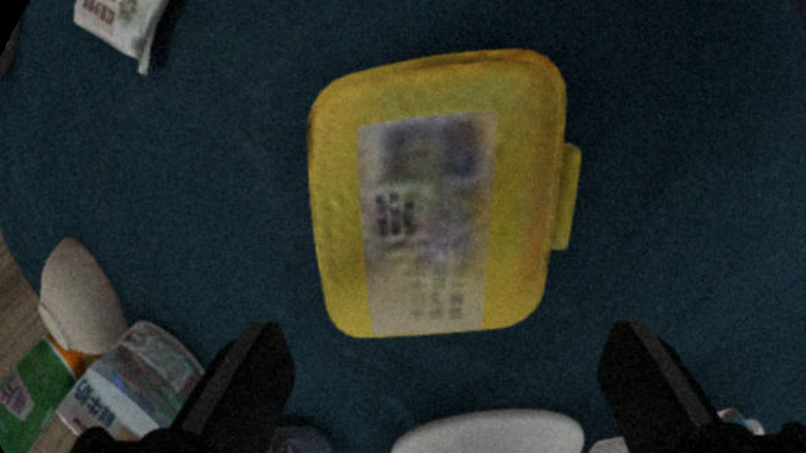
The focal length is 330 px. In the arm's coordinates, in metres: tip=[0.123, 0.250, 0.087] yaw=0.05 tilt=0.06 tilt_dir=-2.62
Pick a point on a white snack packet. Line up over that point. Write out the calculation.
White snack packet: pixel (145, 18)
Where the gripper would land: (450, 292)
Offset right in the picture ≈ -0.142 m
Offset up in the picture ≈ 0.117 m
Picture right, in the arm's axes = (cos(yaw), sin(yaw)) = (cos(0.05), sin(0.05)) = (0.999, 0.050)
Picture up, in the arm's axes = (-sin(yaw), cos(yaw)) = (-0.050, 0.999)
Move = offset right × picture right + offset up × picture up = -0.142 × (0.999, 0.050) + 0.117 × (-0.050, 0.999) = (-0.148, 0.110) m
New position = tip + move = (0.123, 0.250) + (-0.148, 0.110) = (-0.025, 0.360) m
Distance to move = √((-0.148)² + 0.110²) = 0.184 m
Already lined up (within 0.02 m)? 0.184 ≥ 0.02, so no
